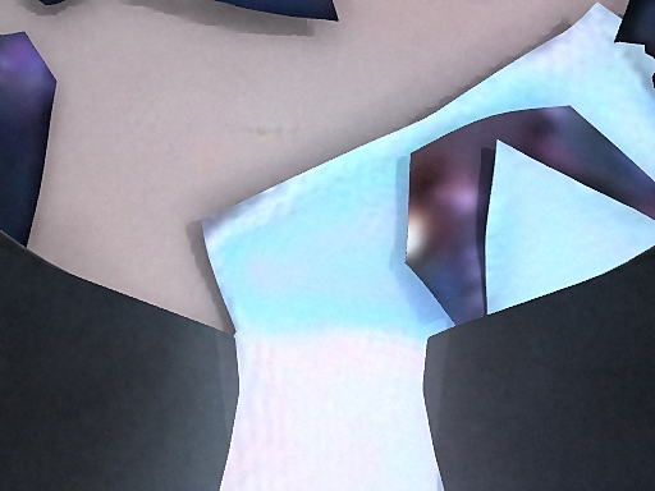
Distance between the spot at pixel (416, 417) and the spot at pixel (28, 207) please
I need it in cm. 14.1 cm
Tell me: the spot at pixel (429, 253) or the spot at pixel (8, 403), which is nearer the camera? the spot at pixel (8, 403)
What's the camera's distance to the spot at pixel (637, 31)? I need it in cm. 19.5 cm
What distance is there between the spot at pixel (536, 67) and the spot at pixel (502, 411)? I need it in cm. 15.6 cm
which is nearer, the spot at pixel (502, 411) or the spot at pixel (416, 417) the spot at pixel (502, 411)
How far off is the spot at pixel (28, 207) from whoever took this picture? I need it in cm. 20.4 cm
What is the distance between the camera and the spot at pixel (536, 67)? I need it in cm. 19.3 cm
